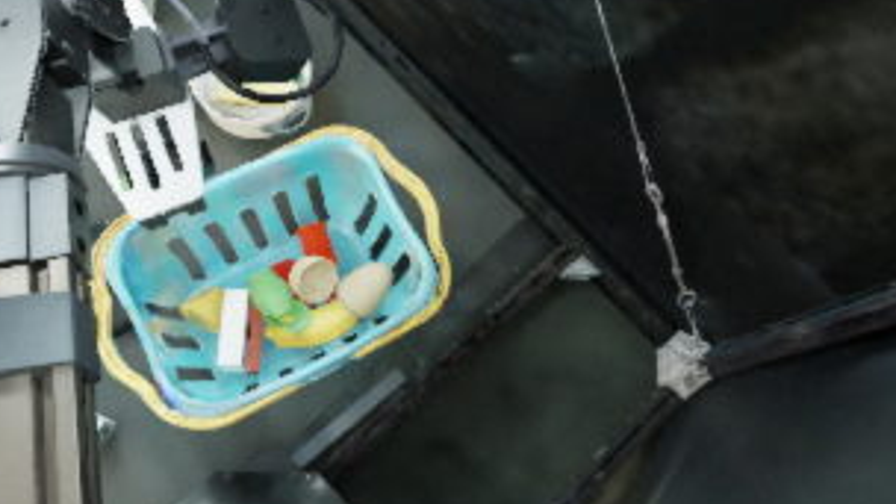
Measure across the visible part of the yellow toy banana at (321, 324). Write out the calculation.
Physical span ≈ 7.5 cm
Edges: (274, 342), (353, 313)
Apparent span = √((353 - 274)² + (342 - 313)²) = 84 px
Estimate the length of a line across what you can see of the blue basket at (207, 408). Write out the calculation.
Physical span ≈ 18.4 cm
Edges: (221, 174), (312, 379)
Apparent span = √((312 - 221)² + (379 - 174)²) = 224 px
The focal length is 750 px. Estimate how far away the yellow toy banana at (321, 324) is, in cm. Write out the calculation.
Depth = focal length · physical span / apparent span = 750 · 7.5 / 84 = 67.0 cm
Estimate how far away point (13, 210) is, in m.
0.27
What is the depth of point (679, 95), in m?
0.51
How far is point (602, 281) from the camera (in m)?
0.75
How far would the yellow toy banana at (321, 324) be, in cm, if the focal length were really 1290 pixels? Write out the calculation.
Depth = focal length · physical span / apparent span = 1290 · 7.5 / 84 = 115.2 cm
